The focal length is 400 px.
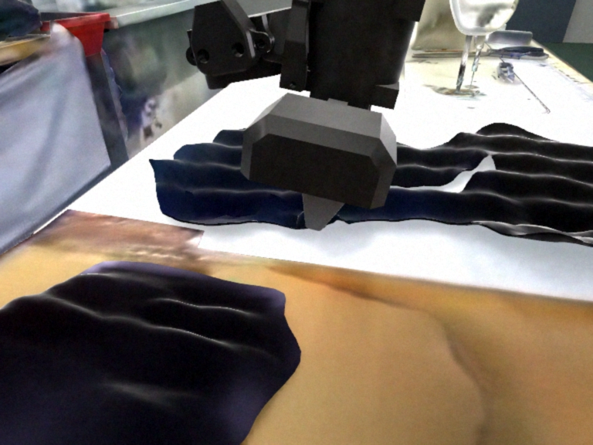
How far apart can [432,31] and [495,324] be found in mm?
758

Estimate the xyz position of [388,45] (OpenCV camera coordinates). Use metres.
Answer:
(0.044, -0.085, 0.193)

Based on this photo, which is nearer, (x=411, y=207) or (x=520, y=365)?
(x=520, y=365)

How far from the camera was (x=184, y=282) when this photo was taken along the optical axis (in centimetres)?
24.0

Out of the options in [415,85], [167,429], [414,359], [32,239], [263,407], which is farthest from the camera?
[415,85]

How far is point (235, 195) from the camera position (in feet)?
1.04

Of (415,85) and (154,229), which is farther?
(415,85)

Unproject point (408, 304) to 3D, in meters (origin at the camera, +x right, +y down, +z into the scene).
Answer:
(0.063, 0.046, 0.226)

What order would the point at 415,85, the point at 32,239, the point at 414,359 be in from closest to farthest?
the point at 414,359, the point at 32,239, the point at 415,85

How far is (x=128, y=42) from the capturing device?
1893 millimetres

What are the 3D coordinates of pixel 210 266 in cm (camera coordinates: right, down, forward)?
(-5.5, 2.8, 25.7)

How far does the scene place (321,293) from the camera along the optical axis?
23.4 cm

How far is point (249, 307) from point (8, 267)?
0.528 feet

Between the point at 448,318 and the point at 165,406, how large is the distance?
14.8 cm

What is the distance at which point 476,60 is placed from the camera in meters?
0.53

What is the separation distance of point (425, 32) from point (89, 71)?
108.2 cm

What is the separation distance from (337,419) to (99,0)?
69.14 inches

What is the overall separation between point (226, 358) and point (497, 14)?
0.52 m

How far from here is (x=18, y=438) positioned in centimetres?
15.1

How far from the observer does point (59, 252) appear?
270mm

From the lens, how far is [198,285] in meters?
0.24

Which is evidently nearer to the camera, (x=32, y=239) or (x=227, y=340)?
(x=227, y=340)

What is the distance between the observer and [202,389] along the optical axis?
166mm
